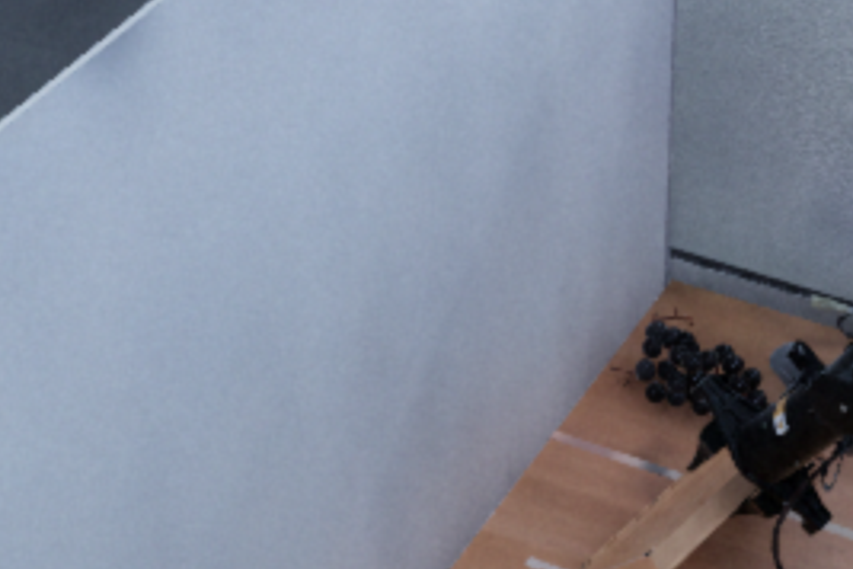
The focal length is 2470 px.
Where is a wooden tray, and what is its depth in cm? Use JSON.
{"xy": [717, 493], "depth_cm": 216.4}
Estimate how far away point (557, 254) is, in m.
2.284
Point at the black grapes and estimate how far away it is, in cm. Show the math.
Pixel: (659, 334)
Opposite edges: (677, 405), (724, 342)
Span in pixels = √((724 − 677)² + (405 − 342)²) = 79 px
True span ≈ 7.8 cm
Distance from the camera = focal length × true span ÷ span in pixels = 2470 × 7.8 ÷ 79 = 243.9 cm
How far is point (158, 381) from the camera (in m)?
1.667
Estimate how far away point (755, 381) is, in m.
2.420
